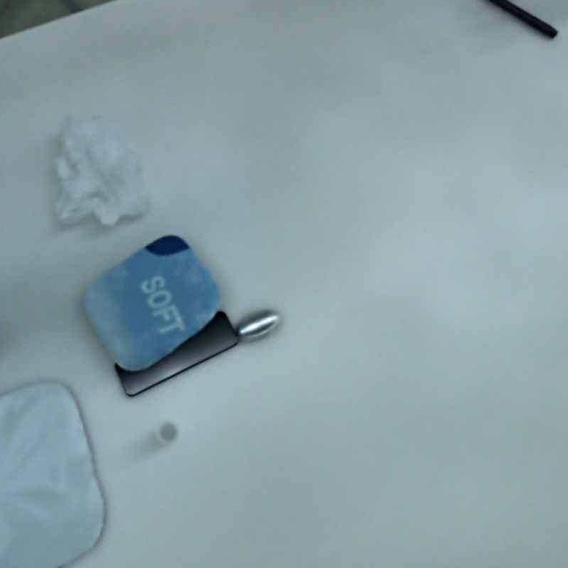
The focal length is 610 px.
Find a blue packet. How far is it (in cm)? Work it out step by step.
Position in the image: (166, 300)
Opposite edges: (100, 337), (205, 267)
Span in the image = √((205 − 100)² + (337 − 267)²) = 126 px
Actual span ≈ 14.2 cm
Depth = focal length × actual span ÷ span in the image = 610 × 14.2 ÷ 126 = 68.7 cm
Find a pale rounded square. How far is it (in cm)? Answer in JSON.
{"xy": [15, 459], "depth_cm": 67.6}
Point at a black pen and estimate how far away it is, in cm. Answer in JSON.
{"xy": [528, 18], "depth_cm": 87.2}
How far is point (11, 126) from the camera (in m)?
0.815
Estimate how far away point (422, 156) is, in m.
0.814
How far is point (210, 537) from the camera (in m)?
0.664
